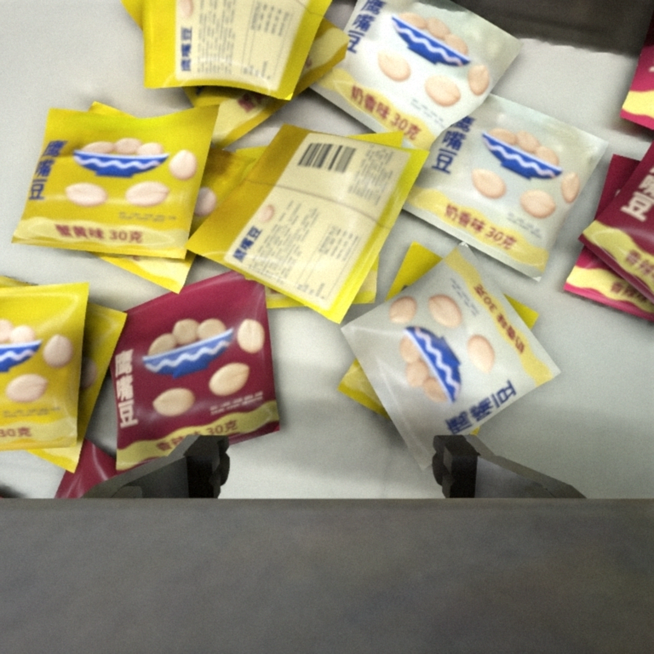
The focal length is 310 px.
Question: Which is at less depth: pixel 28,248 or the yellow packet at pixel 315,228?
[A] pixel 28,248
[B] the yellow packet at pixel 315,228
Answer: B

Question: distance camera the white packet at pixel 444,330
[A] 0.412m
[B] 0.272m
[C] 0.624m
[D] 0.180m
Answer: D

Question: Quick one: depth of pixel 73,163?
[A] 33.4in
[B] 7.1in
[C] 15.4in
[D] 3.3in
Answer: B

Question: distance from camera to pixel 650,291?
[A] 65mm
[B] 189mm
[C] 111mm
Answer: B

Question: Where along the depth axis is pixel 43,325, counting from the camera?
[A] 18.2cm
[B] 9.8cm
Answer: A

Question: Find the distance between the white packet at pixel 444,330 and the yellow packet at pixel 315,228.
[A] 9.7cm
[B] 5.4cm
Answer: A

